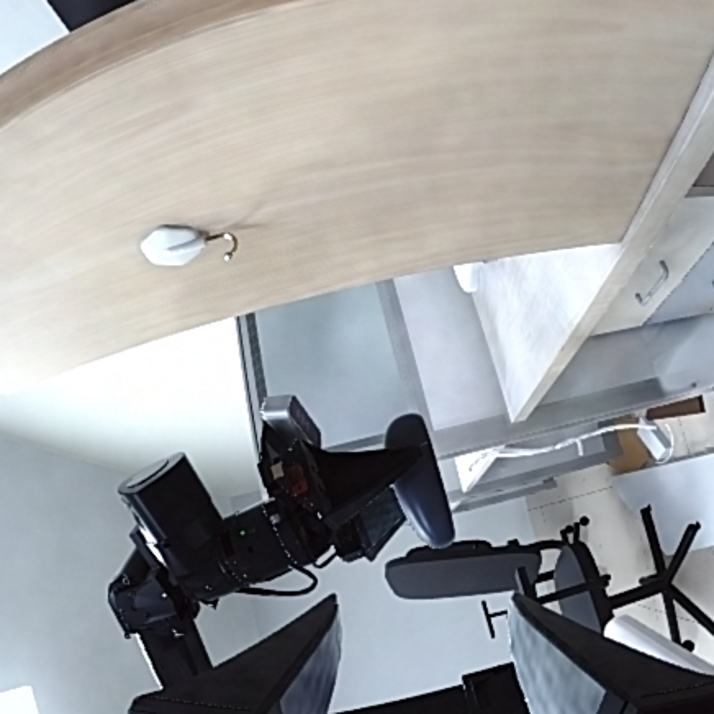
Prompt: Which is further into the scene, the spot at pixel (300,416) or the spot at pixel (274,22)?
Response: The spot at pixel (300,416).

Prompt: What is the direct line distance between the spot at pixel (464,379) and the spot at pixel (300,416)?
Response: ~504 mm.

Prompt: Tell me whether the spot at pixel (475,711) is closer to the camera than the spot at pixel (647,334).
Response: Yes.

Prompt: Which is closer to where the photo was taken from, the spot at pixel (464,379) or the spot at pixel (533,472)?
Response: The spot at pixel (464,379).

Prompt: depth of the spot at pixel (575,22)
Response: ~158 mm.

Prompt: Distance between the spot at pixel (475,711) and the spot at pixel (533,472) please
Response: ~1701 mm.

